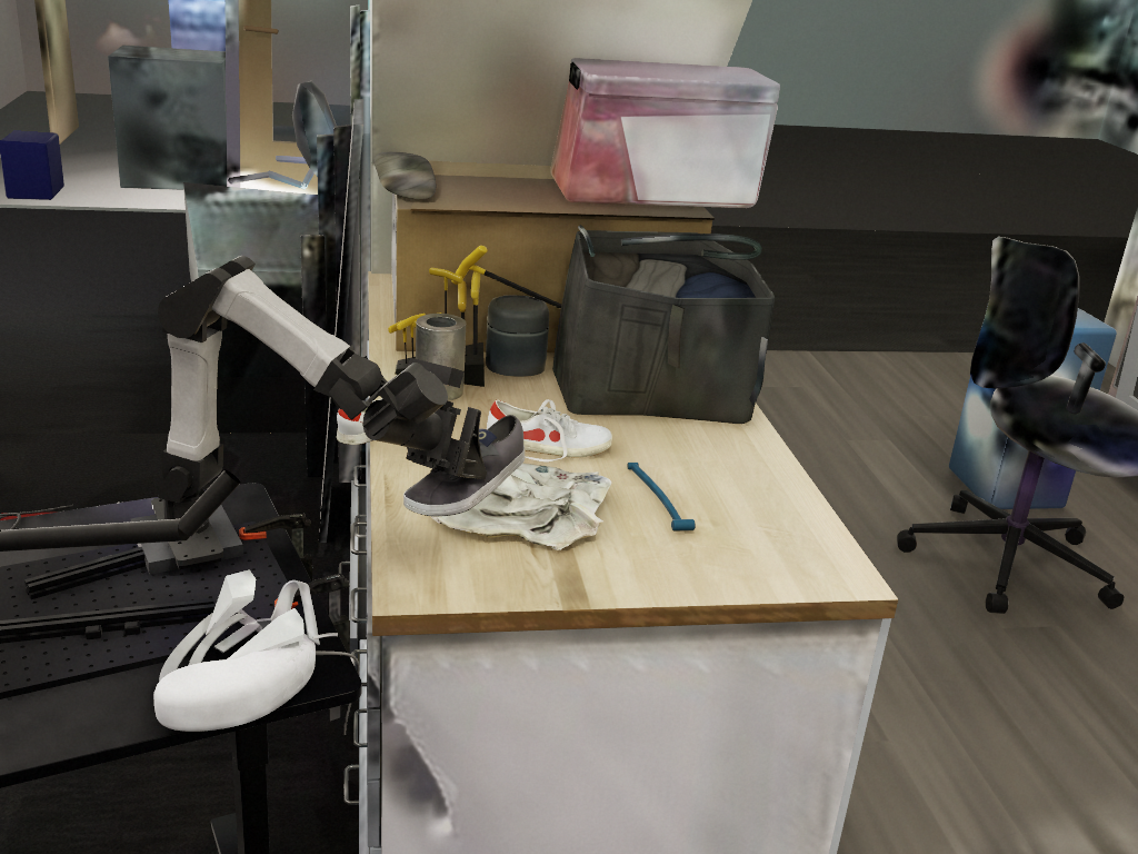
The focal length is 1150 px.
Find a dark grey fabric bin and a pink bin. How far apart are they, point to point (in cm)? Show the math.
Dark grey fabric bin: pixel (682, 317), depth ~ 213.0 cm
Pink bin: pixel (640, 140), depth ~ 250.2 cm
Gap across the image ~ 42.3 cm
Depth gap = 250.2 - 213.0 = 37.2 cm
Total distance = sqrt(gap across the image**2 + depth gap**2) = sqrt(42.3**2 + 37.2**2) = 56.3 cm
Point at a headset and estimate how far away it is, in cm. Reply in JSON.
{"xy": [187, 706], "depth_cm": 141.0}
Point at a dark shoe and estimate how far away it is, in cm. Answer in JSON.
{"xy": [427, 498], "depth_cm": 167.9}
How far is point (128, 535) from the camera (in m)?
1.142
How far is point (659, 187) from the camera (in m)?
2.559
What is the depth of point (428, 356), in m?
2.299
